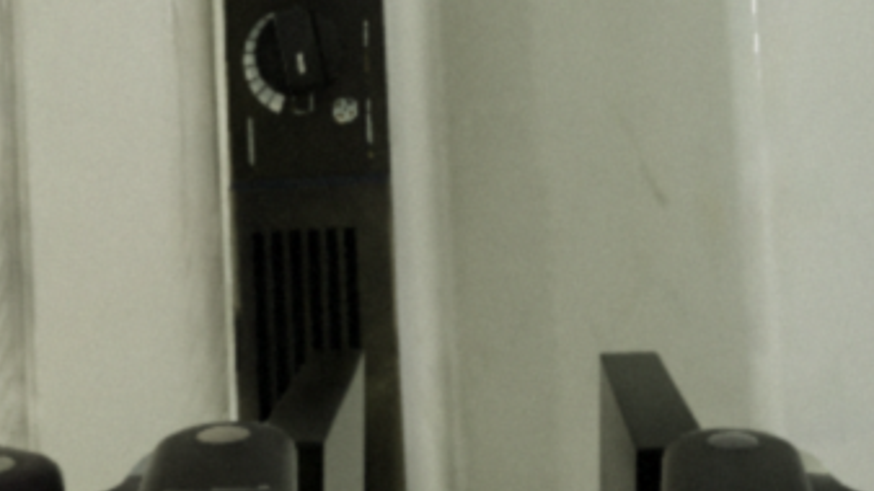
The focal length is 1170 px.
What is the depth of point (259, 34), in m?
0.369
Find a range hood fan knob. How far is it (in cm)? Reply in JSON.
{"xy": [288, 40], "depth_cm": 36.1}
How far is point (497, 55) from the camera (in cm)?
33.1
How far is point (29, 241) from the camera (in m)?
0.368
